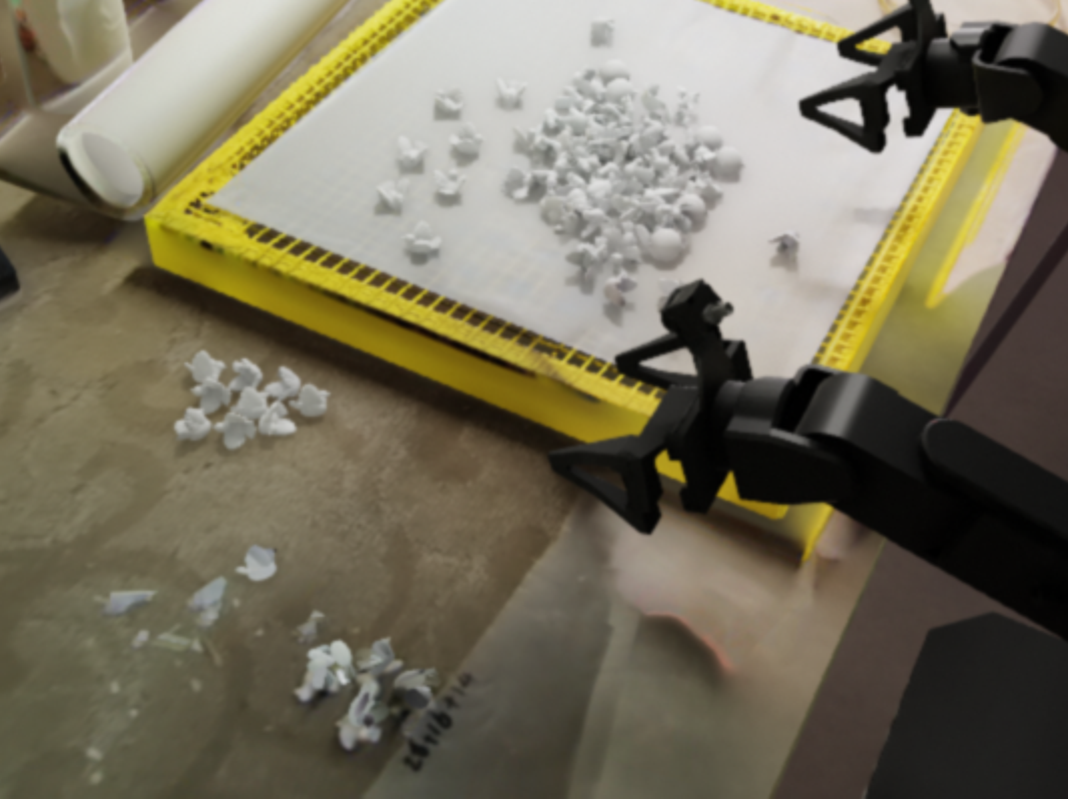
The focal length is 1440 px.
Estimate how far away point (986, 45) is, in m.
1.18
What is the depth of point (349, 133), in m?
1.36
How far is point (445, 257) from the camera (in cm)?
125.6
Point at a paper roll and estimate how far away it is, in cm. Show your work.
Location: (173, 91)
Edge pixels: (160, 40), (238, 117)
Apparent size = √((238 - 160)² + (117 - 40)²) = 110 px
Physical size ≈ 9.8 cm
Distance = focal length · physical size / apparent size = 1440 · 9.8 / 110 = 128.3 cm
